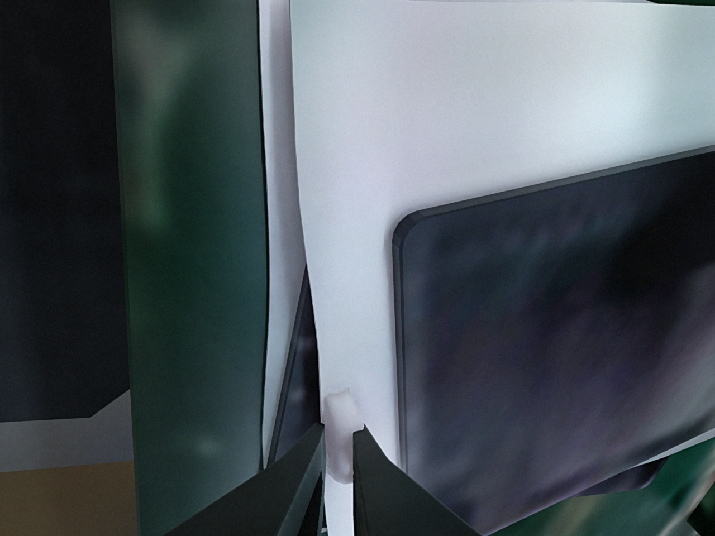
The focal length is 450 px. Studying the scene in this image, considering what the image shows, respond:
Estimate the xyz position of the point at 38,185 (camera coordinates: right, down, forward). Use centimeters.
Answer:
(-37.2, -9.6, 52.6)

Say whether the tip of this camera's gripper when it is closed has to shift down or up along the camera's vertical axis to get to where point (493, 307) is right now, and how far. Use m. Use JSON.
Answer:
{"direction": "up", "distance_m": 0.042}

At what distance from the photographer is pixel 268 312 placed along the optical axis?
0.425 ft

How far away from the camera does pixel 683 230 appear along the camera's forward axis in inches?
5.84

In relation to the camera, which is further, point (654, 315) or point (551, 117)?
point (654, 315)

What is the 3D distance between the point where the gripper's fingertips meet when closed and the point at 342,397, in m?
0.019

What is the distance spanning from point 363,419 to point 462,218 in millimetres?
71

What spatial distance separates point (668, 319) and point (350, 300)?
0.423 ft

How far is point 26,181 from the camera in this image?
1.707 feet

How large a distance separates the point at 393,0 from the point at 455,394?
0.364 ft

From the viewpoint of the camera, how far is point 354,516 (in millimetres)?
120

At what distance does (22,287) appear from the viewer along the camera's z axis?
56.9 cm

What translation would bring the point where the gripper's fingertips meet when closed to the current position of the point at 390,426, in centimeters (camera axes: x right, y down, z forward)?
(1.6, -0.1, 0.8)

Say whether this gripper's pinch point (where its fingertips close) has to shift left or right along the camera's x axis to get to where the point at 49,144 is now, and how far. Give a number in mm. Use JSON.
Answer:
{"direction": "left", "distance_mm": 343}

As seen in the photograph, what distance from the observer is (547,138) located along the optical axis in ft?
0.404

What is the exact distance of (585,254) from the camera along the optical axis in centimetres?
13.6

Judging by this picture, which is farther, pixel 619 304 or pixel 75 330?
pixel 75 330

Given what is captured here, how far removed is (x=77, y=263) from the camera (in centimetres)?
57.8

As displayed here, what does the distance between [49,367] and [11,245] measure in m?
0.183

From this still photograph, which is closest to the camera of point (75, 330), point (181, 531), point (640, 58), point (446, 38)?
point (181, 531)

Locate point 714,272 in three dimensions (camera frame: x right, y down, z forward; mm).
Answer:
(131, 2, 166)

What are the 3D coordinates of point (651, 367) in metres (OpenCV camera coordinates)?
(0.118, 0.040, 0.181)

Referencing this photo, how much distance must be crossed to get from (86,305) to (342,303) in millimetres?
605

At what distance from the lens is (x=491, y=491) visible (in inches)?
7.07

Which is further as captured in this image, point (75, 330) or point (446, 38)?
point (75, 330)

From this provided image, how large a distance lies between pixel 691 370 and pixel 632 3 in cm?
15.4

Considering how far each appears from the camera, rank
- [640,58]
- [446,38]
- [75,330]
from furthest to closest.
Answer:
[75,330], [640,58], [446,38]
